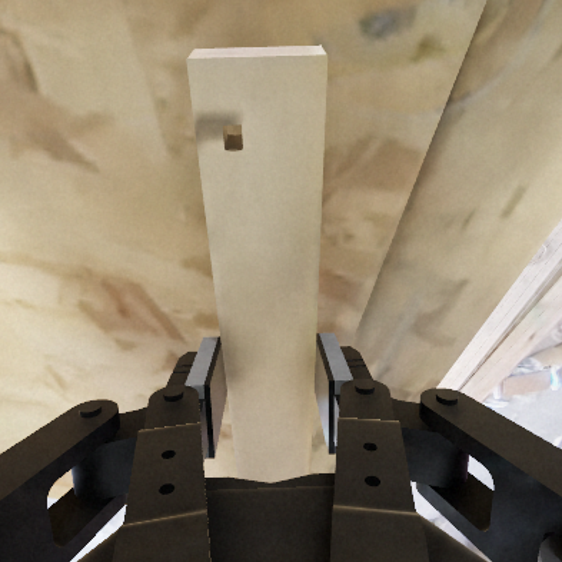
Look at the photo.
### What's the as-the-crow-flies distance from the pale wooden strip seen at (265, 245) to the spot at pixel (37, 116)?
4.0 in

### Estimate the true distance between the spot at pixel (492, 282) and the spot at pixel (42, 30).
8.3 in

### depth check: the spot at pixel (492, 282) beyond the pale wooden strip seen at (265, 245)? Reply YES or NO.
YES

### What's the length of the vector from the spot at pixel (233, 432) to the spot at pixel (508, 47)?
6.8 in

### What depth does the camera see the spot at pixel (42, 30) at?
5.7 in

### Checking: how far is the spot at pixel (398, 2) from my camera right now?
5.7 in

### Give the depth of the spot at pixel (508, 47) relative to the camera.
6.3 in

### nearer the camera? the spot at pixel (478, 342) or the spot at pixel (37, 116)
The spot at pixel (37, 116)

